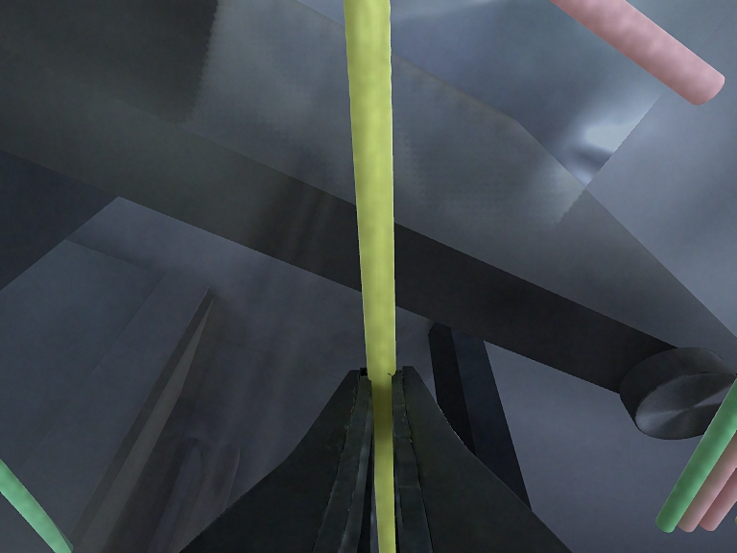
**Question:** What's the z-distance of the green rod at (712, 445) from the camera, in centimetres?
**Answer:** ~13.5 centimetres

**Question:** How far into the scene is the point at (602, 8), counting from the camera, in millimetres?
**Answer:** ~71 millimetres

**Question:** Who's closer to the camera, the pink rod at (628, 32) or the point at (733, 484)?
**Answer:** the pink rod at (628, 32)

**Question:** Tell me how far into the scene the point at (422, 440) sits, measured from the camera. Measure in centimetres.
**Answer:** ~6.2 centimetres

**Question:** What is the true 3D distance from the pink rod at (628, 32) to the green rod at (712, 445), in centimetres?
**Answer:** ~13.0 centimetres

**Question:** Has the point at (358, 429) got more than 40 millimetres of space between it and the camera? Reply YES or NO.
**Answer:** YES

